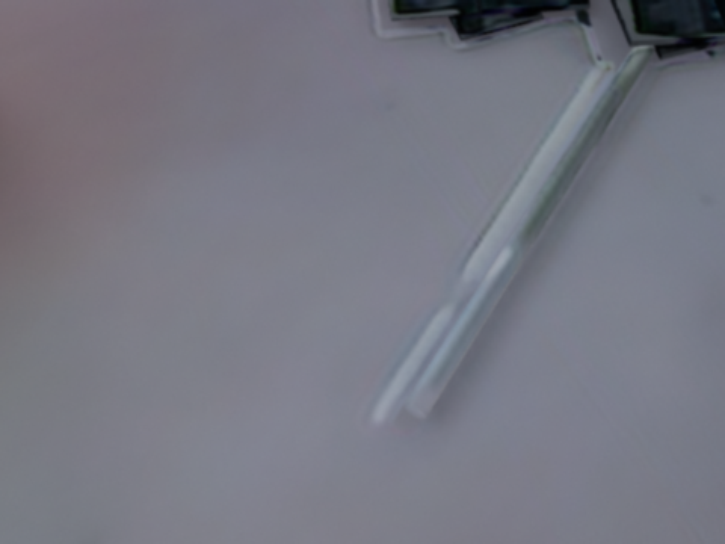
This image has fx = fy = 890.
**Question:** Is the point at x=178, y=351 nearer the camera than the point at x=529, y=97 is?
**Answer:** yep

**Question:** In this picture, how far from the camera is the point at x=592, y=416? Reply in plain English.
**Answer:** The camera is 15.3 cm from the point at x=592, y=416.

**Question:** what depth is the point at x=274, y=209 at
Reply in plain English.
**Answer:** The depth is 17.2 cm.

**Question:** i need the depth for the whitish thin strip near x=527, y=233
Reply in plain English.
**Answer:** 16.4 cm, roughly.

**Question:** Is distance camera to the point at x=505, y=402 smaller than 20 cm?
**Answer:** yep

